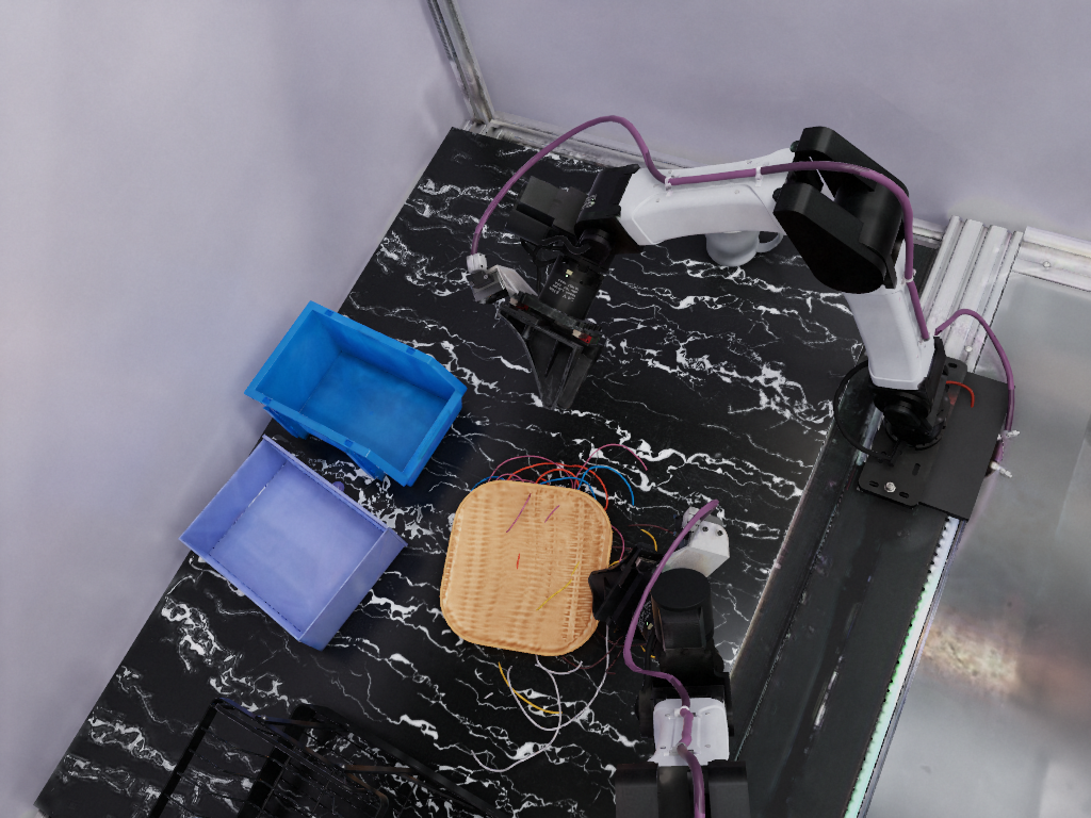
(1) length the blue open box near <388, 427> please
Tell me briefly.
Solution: 0.25 m.
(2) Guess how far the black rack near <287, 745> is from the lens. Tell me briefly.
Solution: Close to 1.10 m.
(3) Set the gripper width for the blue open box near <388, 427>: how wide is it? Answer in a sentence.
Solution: I'd estimate 0.17 m.
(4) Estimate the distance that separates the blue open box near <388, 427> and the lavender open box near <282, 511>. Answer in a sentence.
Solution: The distance is about 0.18 m.
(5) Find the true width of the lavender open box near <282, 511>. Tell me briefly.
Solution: Something like 0.24 m.
